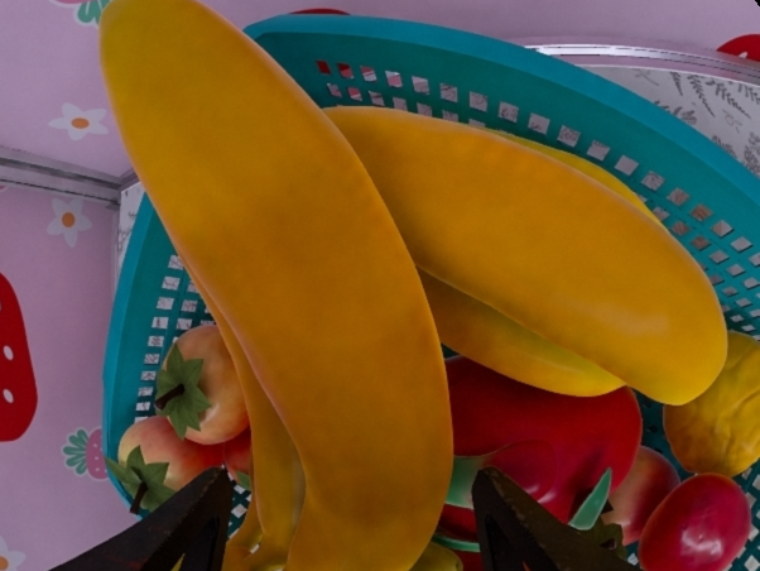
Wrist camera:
sideways offset point [68, 51] vs gripper
A rough figure will do. Write numbers in words. Left eight inches.
Is point [213, 365] within a radius of 2 inches around the gripper fingertips? No.
tool tip to the teal plastic basket near [566, 105], distance please
A rough figure will do. Write numbers in words. Five inches.
How much farther forward along the approach axis is point [68, 51] than the fingertips? A rough figure will do. Write numbers in words. Five inches.
Measure how far point [68, 51] sits above or below the gripper's centerline in the wrist view. A rough figure will do. Write numbers in words. Up seven inches.
